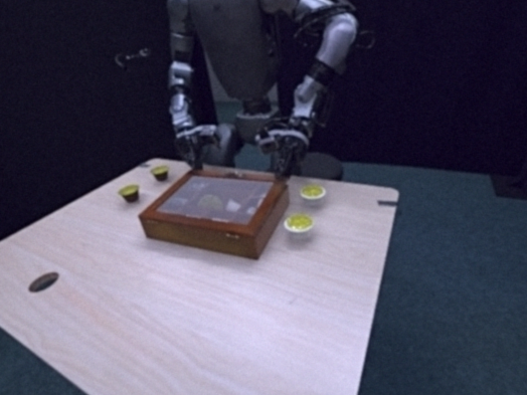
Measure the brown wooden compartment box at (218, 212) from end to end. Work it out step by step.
Actual size ≈ 27.7 cm
Edges: (148, 206), (280, 219)
Size in the image = sqrt((280 - 148)^2 + (219 - 206)^2) = 133 px
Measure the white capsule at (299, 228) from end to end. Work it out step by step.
Actual size ≈ 4.7 cm
Edges: (285, 228), (311, 228)
Size in the image = 311 - 285 = 26 px
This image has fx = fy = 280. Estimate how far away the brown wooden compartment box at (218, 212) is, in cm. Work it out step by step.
Depth = focal length * actual size / size in the image = 280 * 27.7 / 133 = 58.3 cm
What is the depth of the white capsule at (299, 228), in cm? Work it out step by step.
Depth = focal length * actual size / size in the image = 280 * 4.7 / 26 = 50.6 cm
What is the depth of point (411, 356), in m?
0.924
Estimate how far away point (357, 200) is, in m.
0.632
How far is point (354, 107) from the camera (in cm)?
198.7
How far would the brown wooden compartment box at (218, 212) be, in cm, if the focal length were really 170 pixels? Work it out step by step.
Depth = focal length * actual size / size in the image = 170 * 27.7 / 133 = 35.4 cm
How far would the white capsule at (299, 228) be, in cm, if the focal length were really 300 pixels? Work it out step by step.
Depth = focal length * actual size / size in the image = 300 * 4.7 / 26 = 54.2 cm
